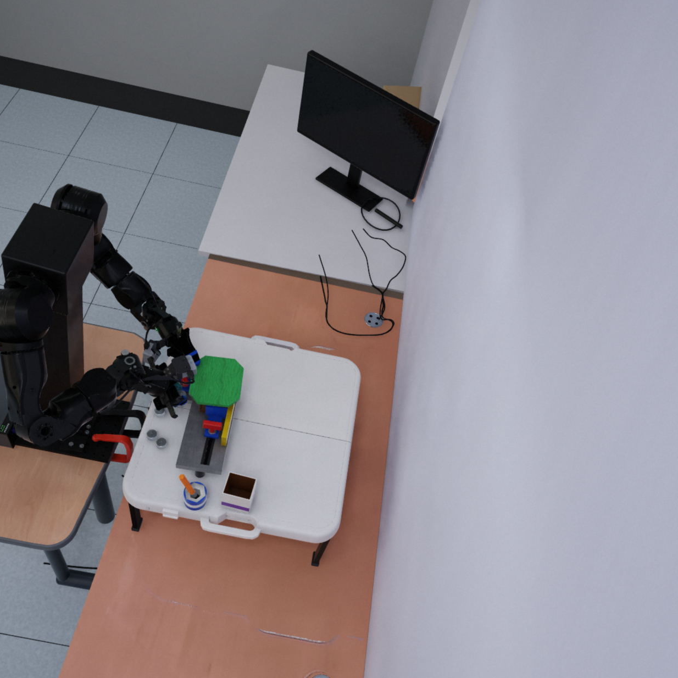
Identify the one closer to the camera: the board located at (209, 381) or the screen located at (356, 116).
The board
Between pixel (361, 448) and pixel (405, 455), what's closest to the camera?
Pixel (405, 455)
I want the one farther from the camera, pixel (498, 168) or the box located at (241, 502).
The box located at (241, 502)
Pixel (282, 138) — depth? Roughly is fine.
2.8 meters
